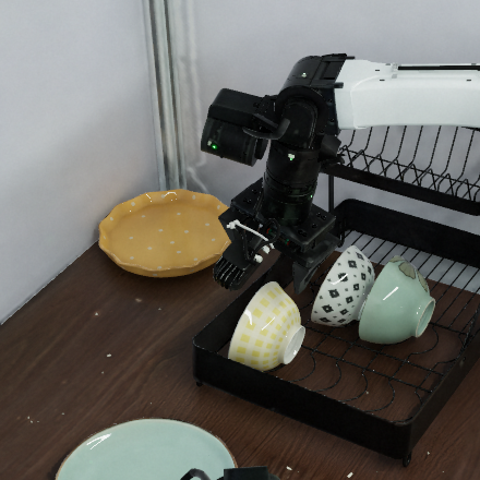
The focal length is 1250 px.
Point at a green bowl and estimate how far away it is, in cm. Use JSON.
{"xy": [400, 289], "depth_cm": 149.9}
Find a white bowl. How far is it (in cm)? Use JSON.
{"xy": [355, 287], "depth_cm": 153.4}
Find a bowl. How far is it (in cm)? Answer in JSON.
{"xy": [273, 326], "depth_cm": 145.4}
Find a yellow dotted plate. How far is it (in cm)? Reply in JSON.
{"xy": [168, 243], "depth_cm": 173.5}
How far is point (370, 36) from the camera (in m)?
1.60
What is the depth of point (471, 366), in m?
1.50
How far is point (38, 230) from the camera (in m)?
1.65
